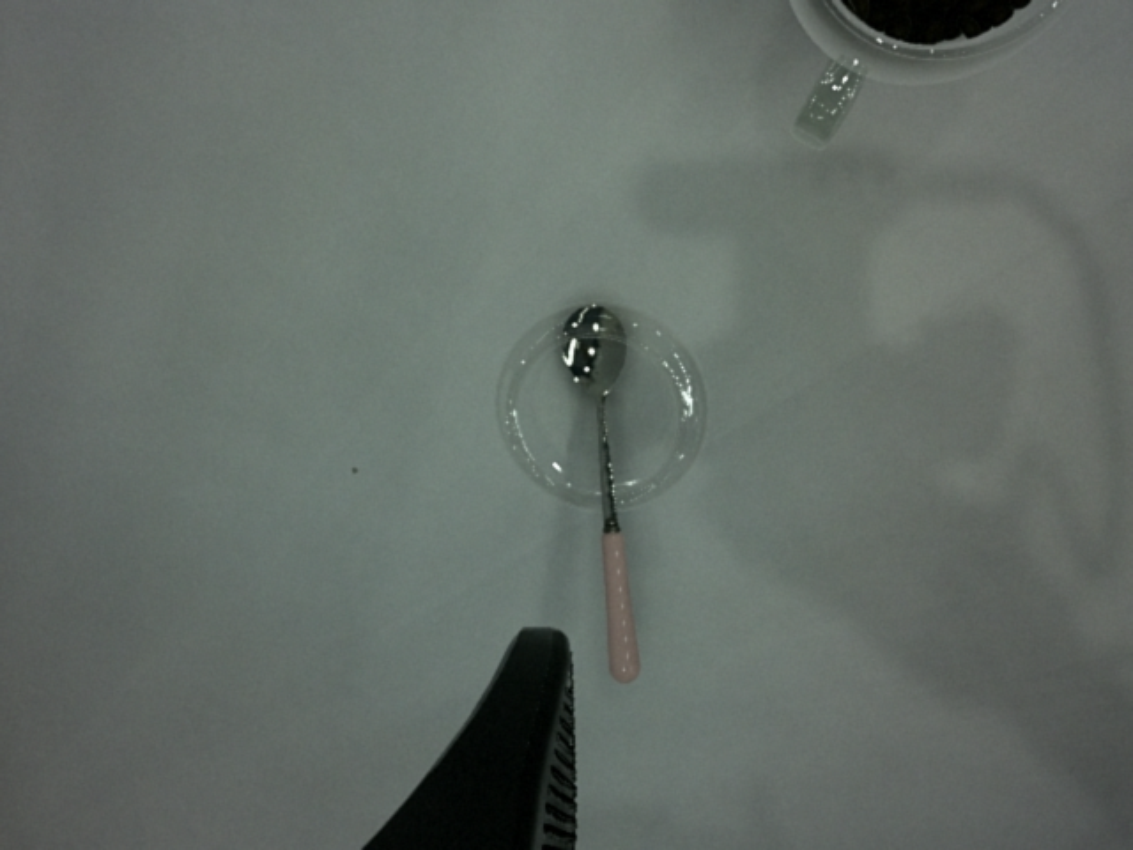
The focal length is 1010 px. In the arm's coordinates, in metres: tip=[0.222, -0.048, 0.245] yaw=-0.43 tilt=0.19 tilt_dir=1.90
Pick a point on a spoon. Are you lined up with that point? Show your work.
Spoon: pixel (588, 363)
Spot straight below the gripper: (825, 306)
Gap right in the image: about -0.096 m
Gap up in the image: about -0.021 m
Image right, in the arm's axes = (cos(yaw), sin(yaw)) = (cos(-0.43), sin(-0.43)) = (0.909, -0.417)
Image up, in the arm's axes = (-sin(yaw), cos(yaw)) = (0.417, 0.909)
Move = gap right * image right + gap up * image up = -0.096 * (0.909, -0.417) + (-0.021) * (0.417, 0.909) = (-0.096, 0.021) m
Goal = tip + move = (0.222, -0.048) + (-0.096, 0.021) = (0.126, -0.027) m
Distance to move = sqrt((-0.096)^2 + 0.021^2) = 0.098 m
Lined up (within 0.02 m)? 0.098 >= 0.02, so no
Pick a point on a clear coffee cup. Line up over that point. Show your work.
Clear coffee cup: pixel (843, 75)
Spot straight below the gripper: (825, 306)
Gap right in the image: about -0.001 m
Gap up in the image: about 0.083 m
Image right, in the arm's axes = (cos(yaw), sin(yaw)) = (cos(-0.43), sin(-0.43)) = (0.909, -0.417)
Image up, in the arm's axes = (-sin(yaw), cos(yaw)) = (0.417, 0.909)
Move = gap right * image right + gap up * image up = -0.001 * (0.909, -0.417) + 0.083 * (0.417, 0.909) = (0.034, 0.076) m
Goal = tip + move = (0.222, -0.048) + (0.034, 0.076) = (0.256, 0.028) m
Distance to move = sqrt(0.034^2 + 0.076^2) = 0.083 m
Lined up before the move (within 0.02 m)? 0.083 >= 0.02, so no
